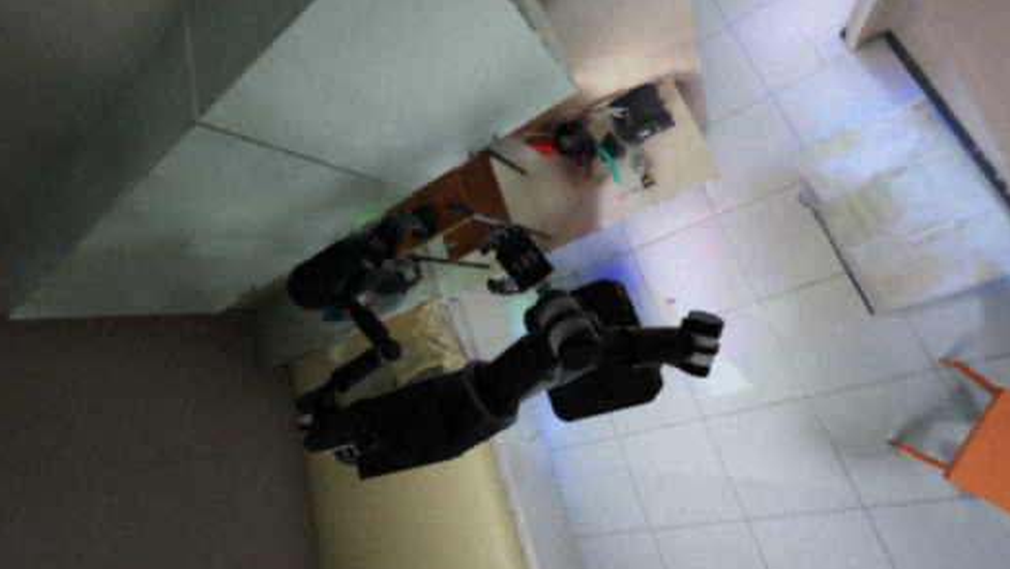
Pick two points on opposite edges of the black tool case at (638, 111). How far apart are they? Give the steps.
Real span ≈ 21.9 cm
Opposite edges: (628, 91), (651, 137)
Span in pixels = √((651 − 628)² + (137 − 91)²) = 51 px
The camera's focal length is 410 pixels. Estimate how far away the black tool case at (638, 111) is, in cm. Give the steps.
Depth = focal length × real span ÷ span in pixels = 410 × 21.9 ÷ 51 = 176.1 cm
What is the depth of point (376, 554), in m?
2.32
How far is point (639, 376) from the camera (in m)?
2.01
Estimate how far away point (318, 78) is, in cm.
80.6
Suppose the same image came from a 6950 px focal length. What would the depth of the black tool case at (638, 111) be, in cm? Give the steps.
Depth = focal length × real span ÷ span in pixels = 6950 × 21.9 ÷ 51 = 2984.4 cm
